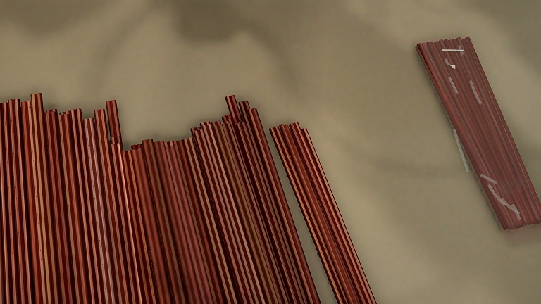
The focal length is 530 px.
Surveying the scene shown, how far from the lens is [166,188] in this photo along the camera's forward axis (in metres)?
0.27

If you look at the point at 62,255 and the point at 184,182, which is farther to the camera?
the point at 184,182

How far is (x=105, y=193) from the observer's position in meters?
0.27

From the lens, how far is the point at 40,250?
9.91 inches

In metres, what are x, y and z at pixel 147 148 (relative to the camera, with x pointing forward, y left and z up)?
(0.279, 0.064, 0.002)

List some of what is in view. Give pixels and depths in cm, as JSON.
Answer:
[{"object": "red straw", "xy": [231, 120], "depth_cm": 29.9}]

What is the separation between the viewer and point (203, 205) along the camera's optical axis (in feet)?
0.90

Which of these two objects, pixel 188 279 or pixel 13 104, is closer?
pixel 188 279

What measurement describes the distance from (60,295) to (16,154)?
0.08m

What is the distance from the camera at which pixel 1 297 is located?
0.788 ft

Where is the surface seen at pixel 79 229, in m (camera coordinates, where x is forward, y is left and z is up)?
(0.256, 0.091, -0.037)

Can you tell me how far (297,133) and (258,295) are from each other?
0.309 ft

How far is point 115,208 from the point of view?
265mm

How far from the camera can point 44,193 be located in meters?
0.26

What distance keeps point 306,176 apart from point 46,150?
0.446ft

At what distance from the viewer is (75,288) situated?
0.24 metres

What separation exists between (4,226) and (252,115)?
0.446ft

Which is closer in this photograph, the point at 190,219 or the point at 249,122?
the point at 190,219
